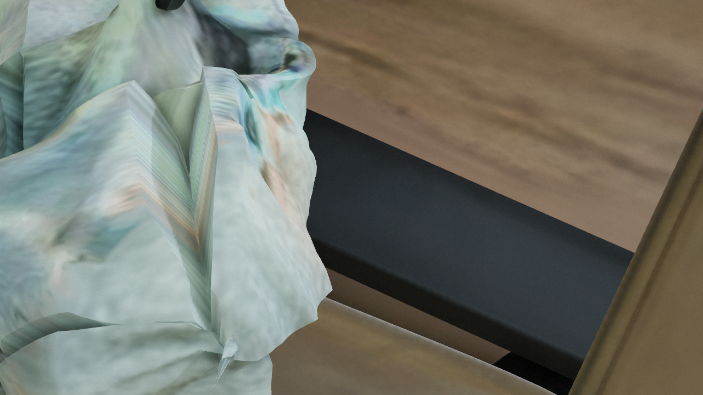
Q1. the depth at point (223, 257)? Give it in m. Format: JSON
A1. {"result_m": 0.66}

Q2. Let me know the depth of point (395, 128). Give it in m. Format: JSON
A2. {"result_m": 1.54}

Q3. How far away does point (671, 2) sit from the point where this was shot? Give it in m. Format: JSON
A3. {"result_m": 1.61}

